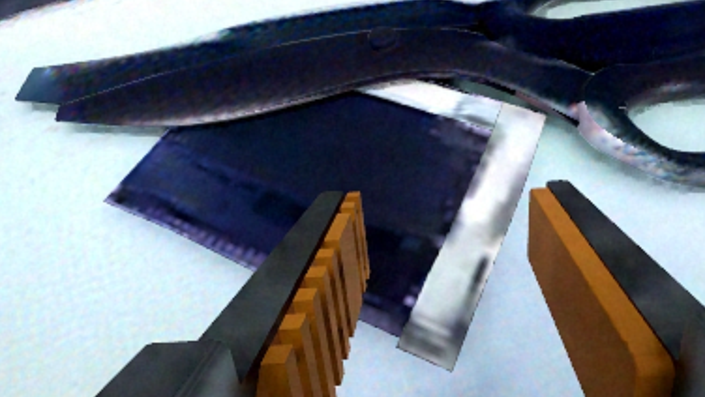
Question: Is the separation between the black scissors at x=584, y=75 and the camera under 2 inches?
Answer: No

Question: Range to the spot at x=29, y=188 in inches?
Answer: About 5.6 inches

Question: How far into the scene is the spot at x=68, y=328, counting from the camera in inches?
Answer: About 4.8 inches

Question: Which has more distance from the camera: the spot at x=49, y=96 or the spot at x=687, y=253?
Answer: The spot at x=49, y=96

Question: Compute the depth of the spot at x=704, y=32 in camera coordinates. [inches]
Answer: About 3.6 inches

